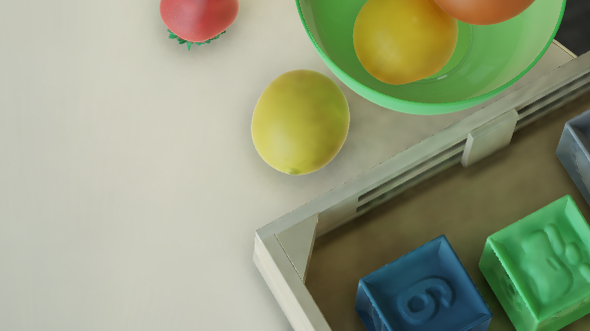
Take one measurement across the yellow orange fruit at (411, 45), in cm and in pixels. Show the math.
Actual span ≈ 5.6 cm
Edge pixels: (369, 0), (436, 72)
Span in pixels = √((436 - 369)² + (72 - 0)²) = 98 px
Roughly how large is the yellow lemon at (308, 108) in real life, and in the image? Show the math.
Actual span ≈ 6.0 cm
Edge pixels: (271, 166), (329, 78)
Span in pixels = √((329 - 271)² + (166 - 78)²) = 105 px
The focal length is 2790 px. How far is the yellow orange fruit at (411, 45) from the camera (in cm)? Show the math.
Depth = focal length × actual span / span in pixels = 2790 × 5.6 / 98 = 159.4 cm
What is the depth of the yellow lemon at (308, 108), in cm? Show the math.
Depth = focal length × actual span / span in pixels = 2790 × 6.0 / 105 = 159.4 cm
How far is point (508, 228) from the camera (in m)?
1.531
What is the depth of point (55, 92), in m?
1.616
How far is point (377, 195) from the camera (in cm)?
157.1
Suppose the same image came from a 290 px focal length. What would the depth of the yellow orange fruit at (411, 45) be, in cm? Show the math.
Depth = focal length × actual span / span in pixels = 290 × 5.6 / 98 = 16.6 cm
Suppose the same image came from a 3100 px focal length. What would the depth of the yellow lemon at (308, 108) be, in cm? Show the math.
Depth = focal length × actual span / span in pixels = 3100 × 6.0 / 105 = 177.1 cm
